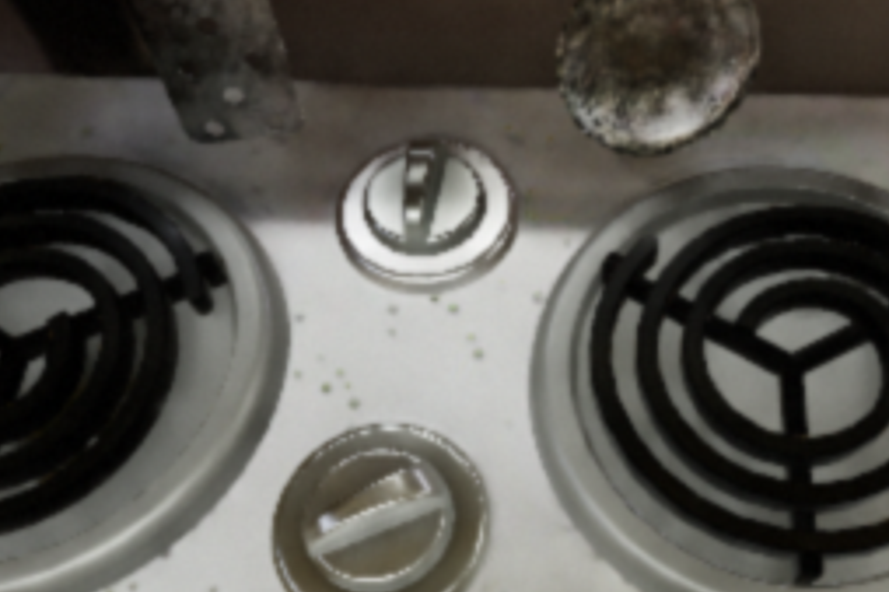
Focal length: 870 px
<question>Width of the stove knob at pixel <407, 197> please.</question>
<answer>3.5 cm</answer>
<question>Given the stove knob at pixel <407, 197> and the hanging spatula at pixel <176, 40>, return the one closer to the camera.</question>
<answer>the hanging spatula</answer>
